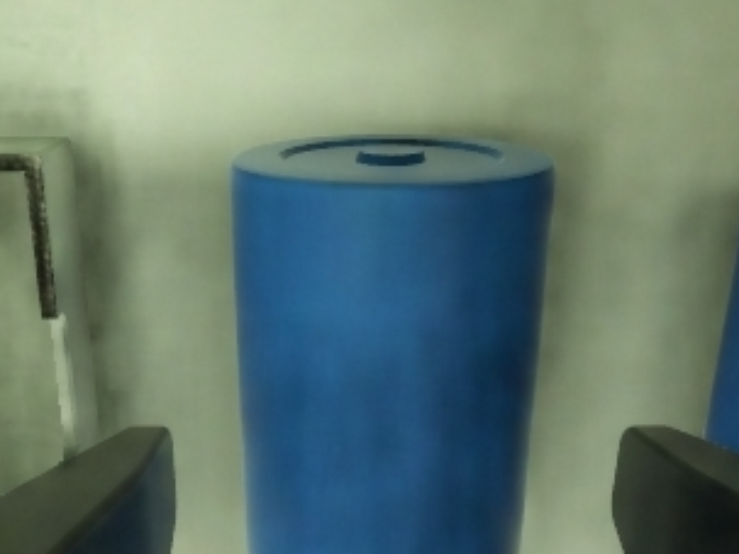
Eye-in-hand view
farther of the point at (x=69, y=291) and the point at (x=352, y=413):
The point at (x=69, y=291).
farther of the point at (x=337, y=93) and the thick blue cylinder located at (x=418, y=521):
The point at (x=337, y=93).
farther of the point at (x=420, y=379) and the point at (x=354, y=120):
The point at (x=354, y=120).
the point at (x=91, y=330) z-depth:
11 centimetres.
